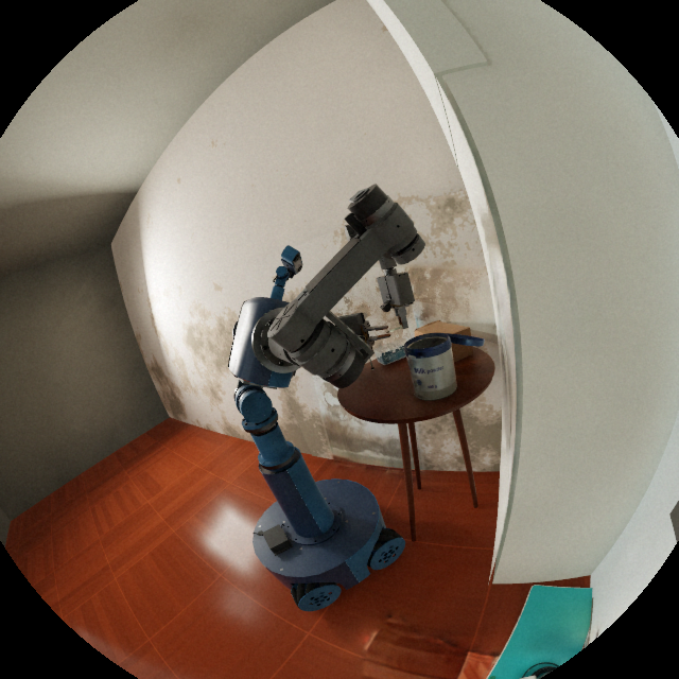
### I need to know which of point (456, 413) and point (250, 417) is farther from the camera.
Point (456, 413)

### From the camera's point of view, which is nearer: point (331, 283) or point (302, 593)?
Point (331, 283)

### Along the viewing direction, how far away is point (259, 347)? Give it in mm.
640 mm

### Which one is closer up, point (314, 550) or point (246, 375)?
Point (246, 375)

